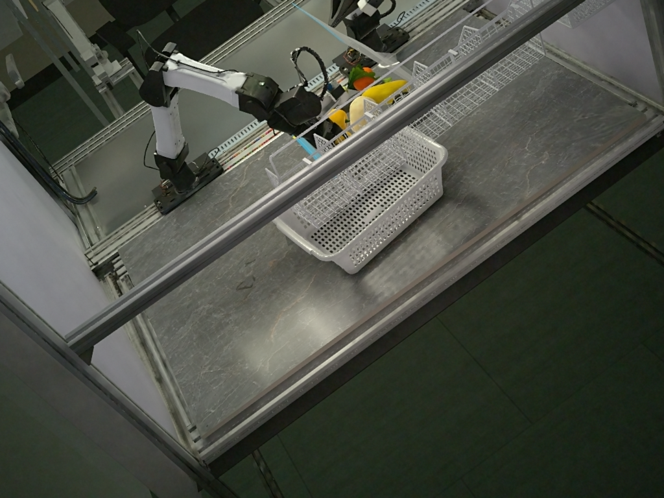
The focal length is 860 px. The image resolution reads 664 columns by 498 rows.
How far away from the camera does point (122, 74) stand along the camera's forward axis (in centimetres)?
283.0

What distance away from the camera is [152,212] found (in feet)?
7.415

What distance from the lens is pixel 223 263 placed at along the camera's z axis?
199.9cm

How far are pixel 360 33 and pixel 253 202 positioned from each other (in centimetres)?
51.5

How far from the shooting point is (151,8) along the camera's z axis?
3495mm

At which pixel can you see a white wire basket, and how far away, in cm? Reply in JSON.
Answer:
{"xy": [451, 125], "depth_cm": 152.3}

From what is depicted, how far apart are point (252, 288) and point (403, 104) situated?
2.076 feet

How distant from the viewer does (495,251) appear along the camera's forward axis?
1.730 meters

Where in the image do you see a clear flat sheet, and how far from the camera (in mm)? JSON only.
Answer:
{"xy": [379, 58], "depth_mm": 1972}

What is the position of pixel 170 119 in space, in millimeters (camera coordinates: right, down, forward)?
(-378, -304, 2019)

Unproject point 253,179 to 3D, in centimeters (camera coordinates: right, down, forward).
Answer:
(-19.8, -17.4, 216.4)

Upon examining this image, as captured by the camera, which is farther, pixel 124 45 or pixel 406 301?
pixel 124 45

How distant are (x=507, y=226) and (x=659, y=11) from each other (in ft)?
1.606

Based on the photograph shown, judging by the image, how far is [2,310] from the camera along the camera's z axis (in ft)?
4.264

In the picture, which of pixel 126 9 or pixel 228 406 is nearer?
pixel 228 406

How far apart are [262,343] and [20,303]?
58.5cm

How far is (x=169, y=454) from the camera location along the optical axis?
1615 millimetres

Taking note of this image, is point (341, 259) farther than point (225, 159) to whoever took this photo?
No

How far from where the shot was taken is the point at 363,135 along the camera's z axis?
1444 mm
